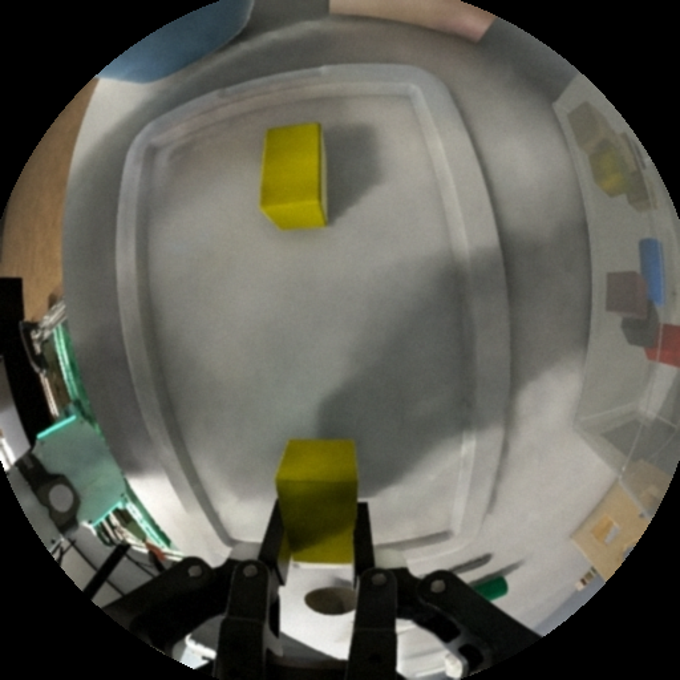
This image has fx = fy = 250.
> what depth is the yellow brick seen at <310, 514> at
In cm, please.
7.6
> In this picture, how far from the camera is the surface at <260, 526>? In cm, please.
12.8
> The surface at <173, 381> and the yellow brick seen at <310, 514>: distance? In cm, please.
10.0
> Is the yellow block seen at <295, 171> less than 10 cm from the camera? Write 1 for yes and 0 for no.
1
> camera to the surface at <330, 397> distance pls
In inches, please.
4.4
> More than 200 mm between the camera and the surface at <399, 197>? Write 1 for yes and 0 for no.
0
